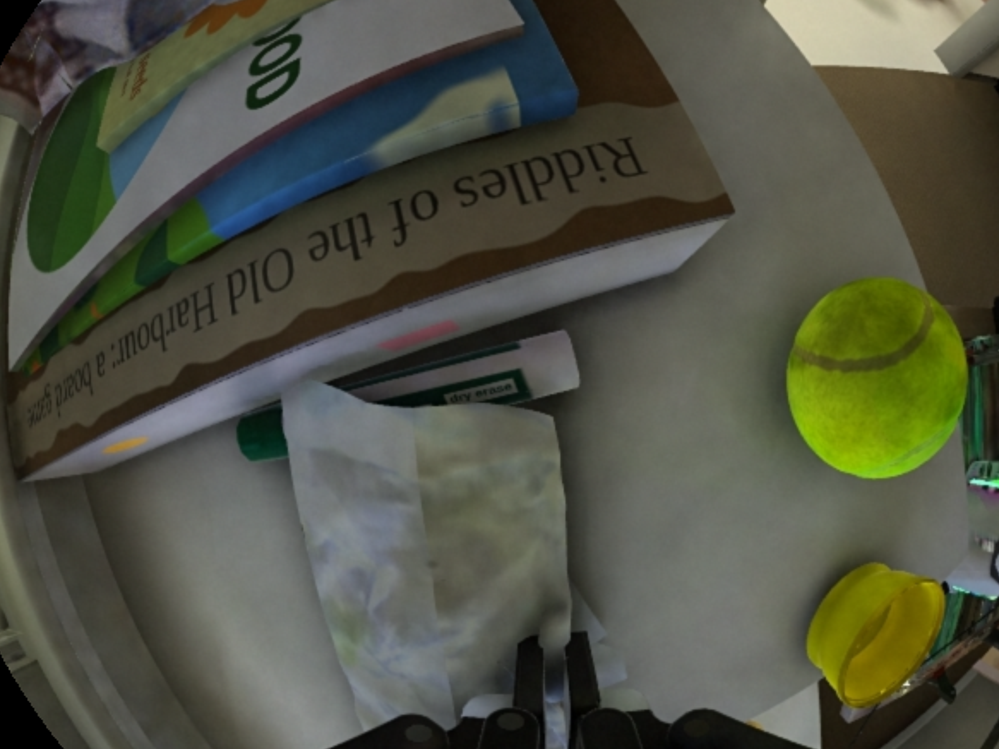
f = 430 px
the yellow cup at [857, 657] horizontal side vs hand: Right.
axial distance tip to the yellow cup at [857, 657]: 1.2 centimetres.
